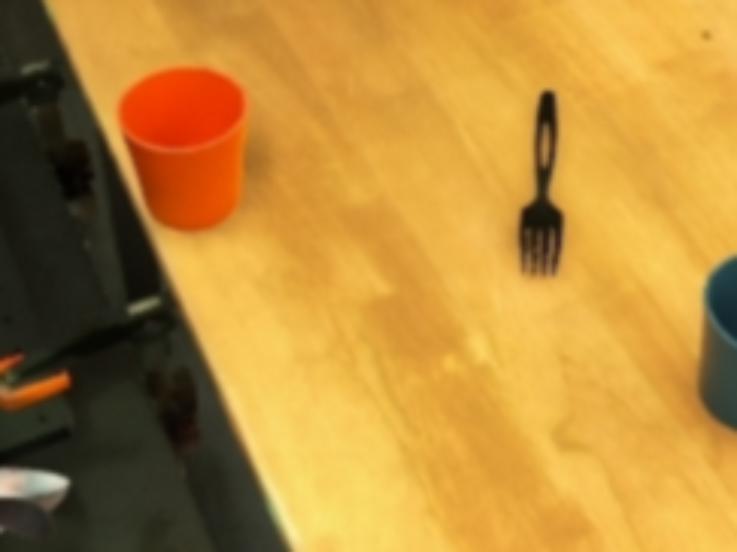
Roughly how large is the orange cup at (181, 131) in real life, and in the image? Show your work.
Actual size ~ 10.2 cm
Opposite edges: (181, 66), (181, 229)
Apparent size = 229 - 66 = 163 px
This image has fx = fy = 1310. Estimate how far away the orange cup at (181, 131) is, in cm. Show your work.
Depth = focal length * actual size / apparent size = 1310 * 10.2 / 163 = 82.0 cm
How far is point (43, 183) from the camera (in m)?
0.859
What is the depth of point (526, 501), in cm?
70.4
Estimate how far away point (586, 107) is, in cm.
95.0
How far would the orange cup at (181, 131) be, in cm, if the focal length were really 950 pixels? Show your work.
Depth = focal length * actual size / apparent size = 950 * 10.2 / 163 = 59.4 cm
